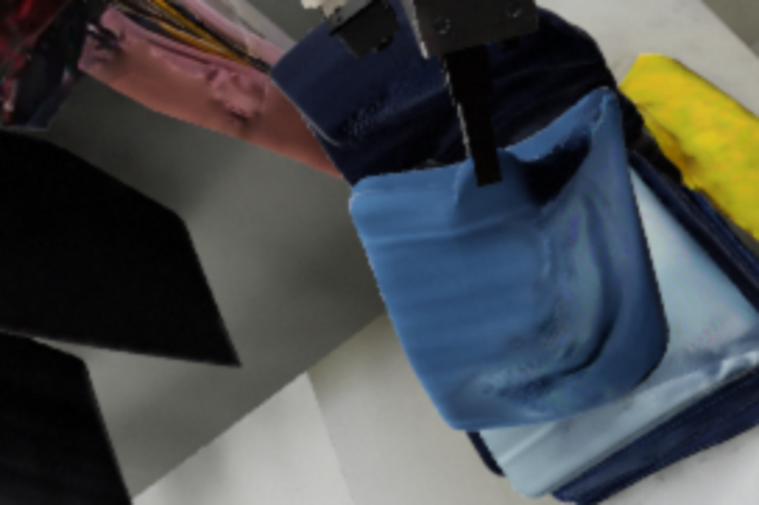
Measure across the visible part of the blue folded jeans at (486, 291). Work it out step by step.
Real size ≈ 15.1 cm
Endpoints: (393, 327), (644, 231)
Size in pixels = √((644 - 393)² + (327 - 231)²) = 269 px
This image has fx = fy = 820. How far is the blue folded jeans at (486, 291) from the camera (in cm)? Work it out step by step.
Depth = focal length × real size / size in pixels = 820 × 15.1 / 269 = 46.0 cm
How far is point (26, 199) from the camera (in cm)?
139.4
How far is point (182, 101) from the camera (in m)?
1.225
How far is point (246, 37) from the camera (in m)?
1.473
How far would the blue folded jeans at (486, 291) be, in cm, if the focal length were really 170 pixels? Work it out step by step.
Depth = focal length × real size / size in pixels = 170 × 15.1 / 269 = 9.5 cm
